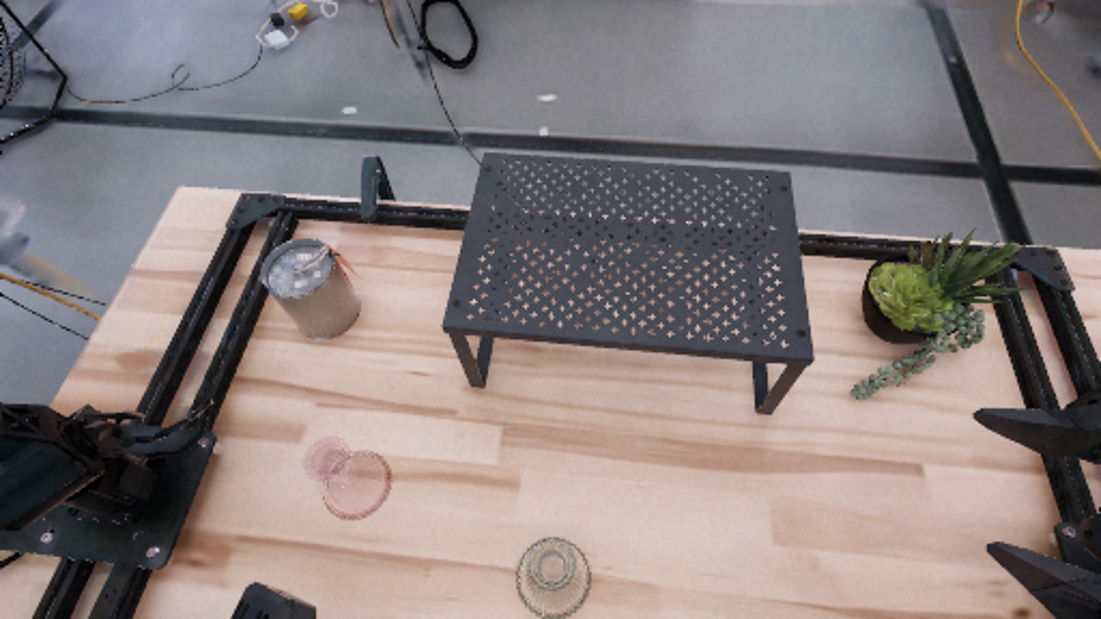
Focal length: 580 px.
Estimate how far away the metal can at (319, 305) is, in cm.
61.4
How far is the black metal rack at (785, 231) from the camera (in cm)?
52.9
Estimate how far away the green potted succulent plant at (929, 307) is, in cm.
61.1
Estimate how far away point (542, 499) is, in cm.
57.0
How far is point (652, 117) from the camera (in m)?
2.036
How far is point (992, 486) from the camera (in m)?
0.566
